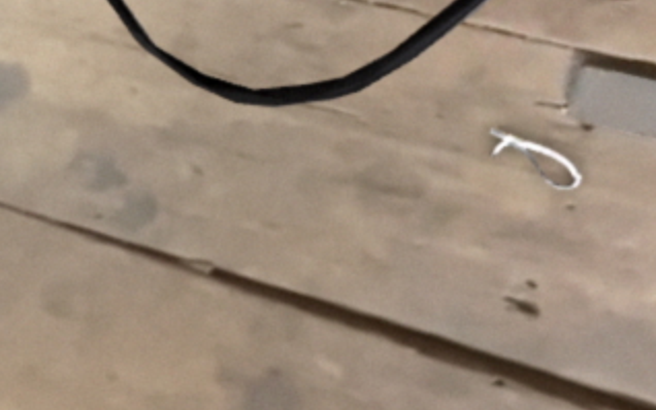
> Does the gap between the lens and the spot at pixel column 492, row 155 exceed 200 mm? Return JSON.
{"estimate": true}
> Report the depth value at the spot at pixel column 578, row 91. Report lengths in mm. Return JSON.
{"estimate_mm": 484}
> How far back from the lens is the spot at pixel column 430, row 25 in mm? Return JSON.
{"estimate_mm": 175}
